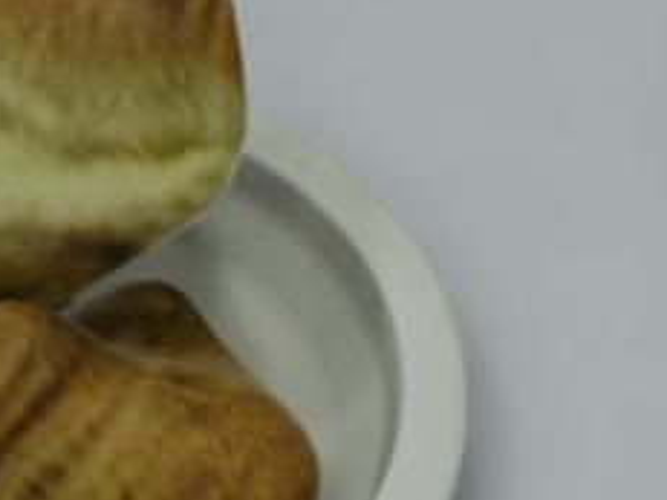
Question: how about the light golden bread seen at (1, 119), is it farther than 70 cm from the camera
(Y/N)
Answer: N

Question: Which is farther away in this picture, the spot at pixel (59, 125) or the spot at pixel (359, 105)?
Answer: My answer is the spot at pixel (359, 105).

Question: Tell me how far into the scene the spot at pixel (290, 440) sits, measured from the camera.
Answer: It's about 48.9 cm away.

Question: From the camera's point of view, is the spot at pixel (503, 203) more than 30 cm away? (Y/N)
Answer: Y

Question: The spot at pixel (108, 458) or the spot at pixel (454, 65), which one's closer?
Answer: The spot at pixel (108, 458) is nearer.

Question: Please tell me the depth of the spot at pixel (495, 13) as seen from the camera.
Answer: Roughly 59.5 cm.

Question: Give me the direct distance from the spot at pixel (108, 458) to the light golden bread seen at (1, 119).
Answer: Close to 5.0 cm.

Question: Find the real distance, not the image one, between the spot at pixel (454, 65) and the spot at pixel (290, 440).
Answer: Close to 11.5 cm.

